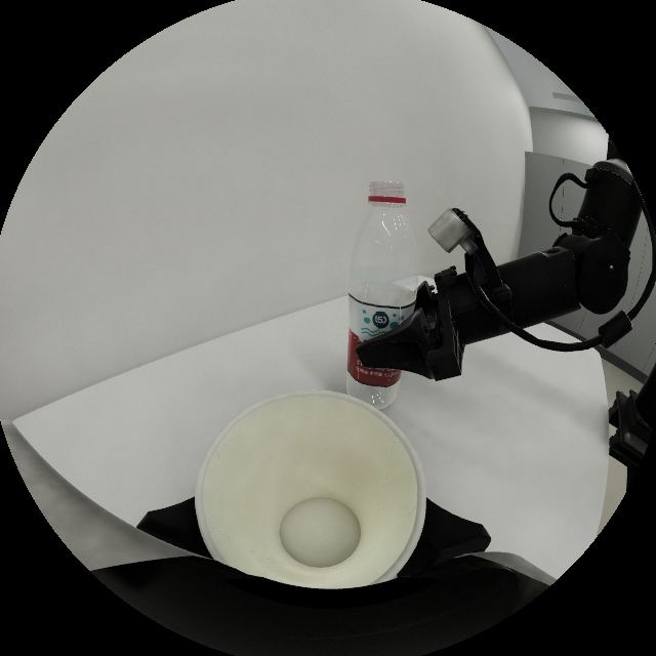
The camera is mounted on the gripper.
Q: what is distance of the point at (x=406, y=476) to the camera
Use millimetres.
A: 75 mm
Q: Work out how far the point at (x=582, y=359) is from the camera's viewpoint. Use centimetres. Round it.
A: 27 cm
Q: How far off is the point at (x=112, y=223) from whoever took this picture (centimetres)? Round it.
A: 23 cm
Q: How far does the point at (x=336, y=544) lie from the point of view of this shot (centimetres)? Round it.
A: 11 cm
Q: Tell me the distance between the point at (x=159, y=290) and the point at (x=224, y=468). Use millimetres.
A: 359 mm
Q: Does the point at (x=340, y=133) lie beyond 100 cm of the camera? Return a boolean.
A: False
